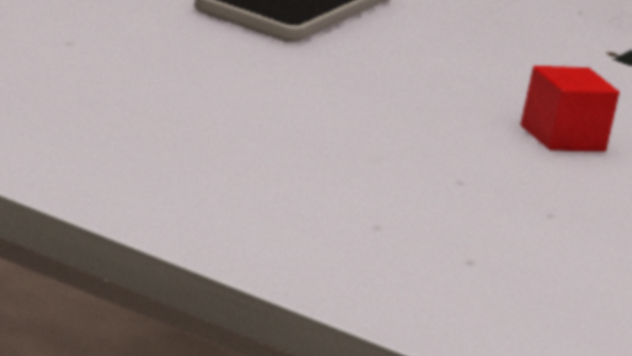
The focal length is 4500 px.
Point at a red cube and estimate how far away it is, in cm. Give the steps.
Location: (549, 116)
Edges: (525, 99), (613, 119)
Apparent size = √((613 - 525)² + (119 - 99)²) = 90 px
True size ≈ 5.5 cm
Depth = focal length · true size / apparent size = 4500 · 5.5 / 90 = 275.0 cm
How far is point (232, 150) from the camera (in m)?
2.602
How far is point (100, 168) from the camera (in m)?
2.536
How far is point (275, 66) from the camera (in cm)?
275.6
